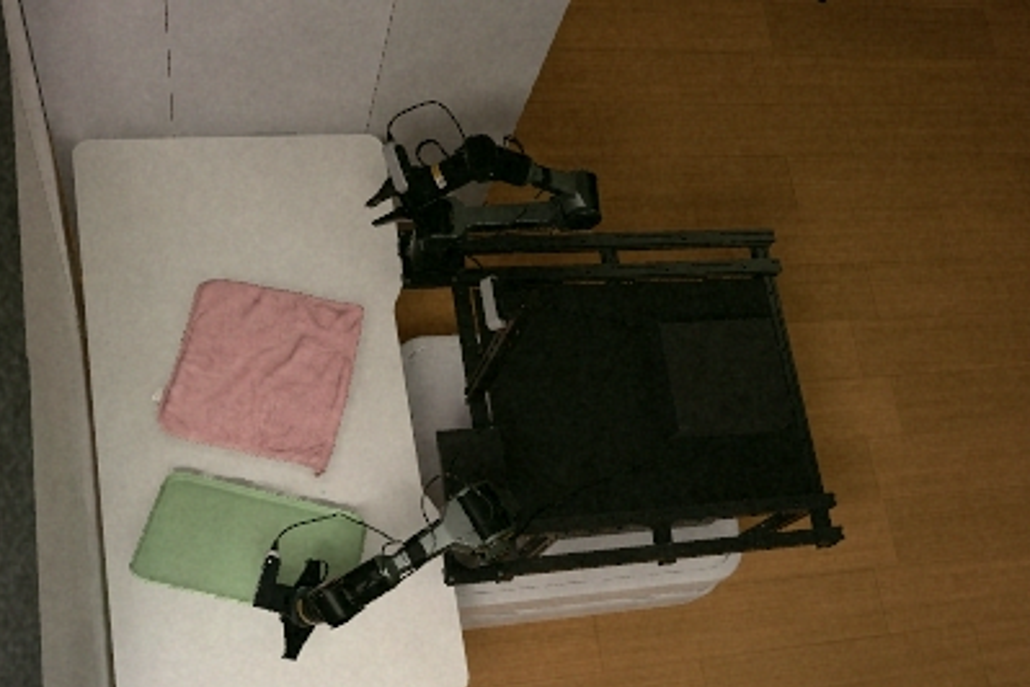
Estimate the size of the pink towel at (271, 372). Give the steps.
True size ≈ 32.9 cm
Endpoints: (180, 347), (347, 394)
Size in pixels = √((347 − 180)² + (394 − 347)²) = 173 px
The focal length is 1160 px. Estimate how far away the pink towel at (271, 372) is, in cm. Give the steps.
Depth = focal length × true size ÷ size in pixels = 1160 × 32.9 ÷ 173 = 220.6 cm
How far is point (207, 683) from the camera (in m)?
2.051
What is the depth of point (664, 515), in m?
2.310
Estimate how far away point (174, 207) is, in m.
2.302
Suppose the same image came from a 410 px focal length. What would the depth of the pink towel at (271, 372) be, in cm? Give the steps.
Depth = focal length × true size ÷ size in pixels = 410 × 32.9 ÷ 173 = 78.0 cm
